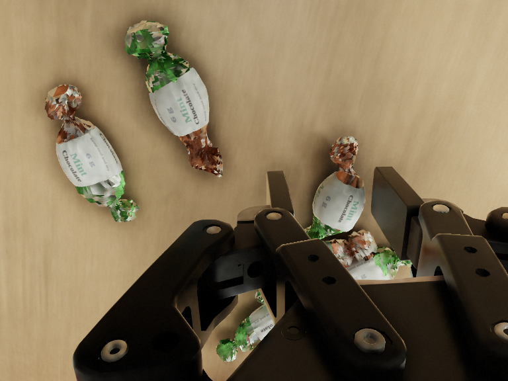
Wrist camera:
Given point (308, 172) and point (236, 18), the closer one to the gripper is point (308, 172).
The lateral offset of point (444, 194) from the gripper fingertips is 5.6 cm to the right.
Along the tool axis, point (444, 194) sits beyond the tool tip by 1.0 cm.
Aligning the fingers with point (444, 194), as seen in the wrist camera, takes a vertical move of 0.8 cm down.
